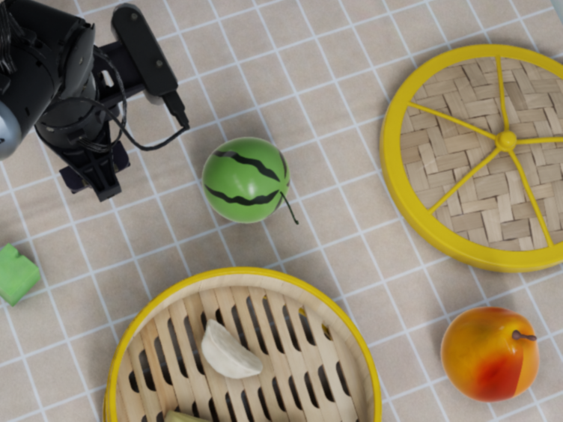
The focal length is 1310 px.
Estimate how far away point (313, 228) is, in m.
1.145
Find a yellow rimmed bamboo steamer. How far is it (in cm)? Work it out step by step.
Position in the image: (329, 317)
Opposite edges: (118, 344), (366, 344)
Apparent size = 366 − 118 = 248 px
True size ≈ 19.8 cm
Depth = focal length × true size ÷ apparent size = 1310 × 19.8 ÷ 248 = 104.6 cm
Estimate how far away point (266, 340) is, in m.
1.078
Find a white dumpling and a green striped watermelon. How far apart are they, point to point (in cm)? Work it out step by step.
White dumpling: pixel (233, 359), depth ≈ 104.7 cm
Green striped watermelon: pixel (257, 168), depth ≈ 108.0 cm
Gap across the image ≈ 15.5 cm
Depth gap = 108.0 − 104.7 = 3.3 cm
Distance = √(gap across the image² + depth gap²) = √(15.5² + 3.3²) = 15.8 cm
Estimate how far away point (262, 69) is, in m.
1.197
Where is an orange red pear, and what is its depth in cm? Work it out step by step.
Position in the image: (478, 363)
Opposite edges: (441, 354), (538, 354)
Apparent size = 538 − 441 = 97 px
True size ≈ 7.8 cm
Depth = focal length × true size ÷ apparent size = 1310 × 7.8 ÷ 97 = 105.3 cm
